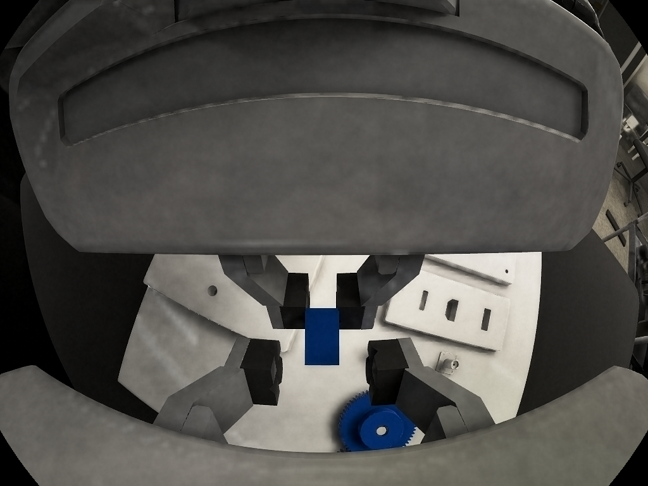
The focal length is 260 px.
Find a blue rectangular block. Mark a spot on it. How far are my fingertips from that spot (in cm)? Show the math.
Where the fingertips would meet: at (324, 352), depth ~ 8.7 cm
Blue rectangular block: at (324, 351), depth ~ 8.5 cm
Ahead = object depth - fingertip depth = 8.5 - 8.7 = -0.2 cm
Right of the fingertips ~ 0.0 cm
Down from the fingertips ~ -0.1 cm
Straight-line distance = sqrt(ahead**2 + right**2 + down**2) = sqrt((-0.2)**2 + 0.0**2 + (-0.1)**2) = 0.2 cm
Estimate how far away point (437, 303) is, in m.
0.196
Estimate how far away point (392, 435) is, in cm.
14.9
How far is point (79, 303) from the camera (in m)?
0.208
